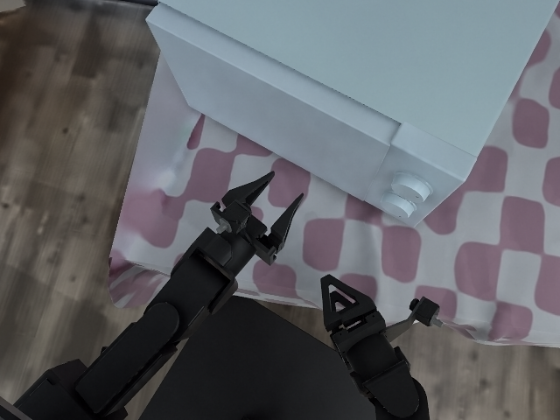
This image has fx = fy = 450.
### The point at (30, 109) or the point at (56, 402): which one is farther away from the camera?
the point at (30, 109)

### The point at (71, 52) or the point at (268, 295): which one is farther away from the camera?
the point at (71, 52)

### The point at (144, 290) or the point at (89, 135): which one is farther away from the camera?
the point at (89, 135)

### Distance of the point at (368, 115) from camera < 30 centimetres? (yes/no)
no

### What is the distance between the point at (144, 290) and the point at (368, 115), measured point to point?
68.7 centimetres

